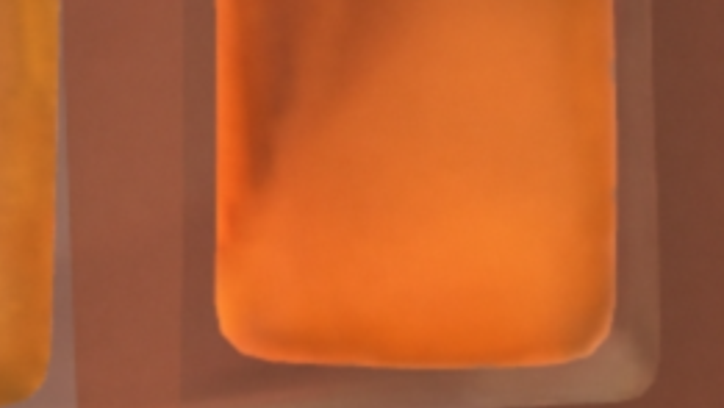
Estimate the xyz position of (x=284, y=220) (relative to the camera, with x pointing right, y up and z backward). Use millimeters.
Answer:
(-6, -1, -116)

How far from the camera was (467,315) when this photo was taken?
0.115 meters

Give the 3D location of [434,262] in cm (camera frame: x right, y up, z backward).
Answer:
(0.6, -0.5, -11.5)

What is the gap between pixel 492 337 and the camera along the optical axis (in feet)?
0.380

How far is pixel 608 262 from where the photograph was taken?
11.8 centimetres

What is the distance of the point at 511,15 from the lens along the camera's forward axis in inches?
4.56

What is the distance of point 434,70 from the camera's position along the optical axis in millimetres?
116

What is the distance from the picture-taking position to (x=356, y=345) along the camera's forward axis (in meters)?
0.118

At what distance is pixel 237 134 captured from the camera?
0.388ft

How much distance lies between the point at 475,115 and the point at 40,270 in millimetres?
51

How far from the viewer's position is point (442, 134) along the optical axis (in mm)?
116

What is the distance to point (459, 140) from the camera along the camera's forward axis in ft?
0.379

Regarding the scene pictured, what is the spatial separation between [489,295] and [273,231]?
18 millimetres

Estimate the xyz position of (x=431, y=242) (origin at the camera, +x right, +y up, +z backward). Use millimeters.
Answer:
(6, -3, -115)
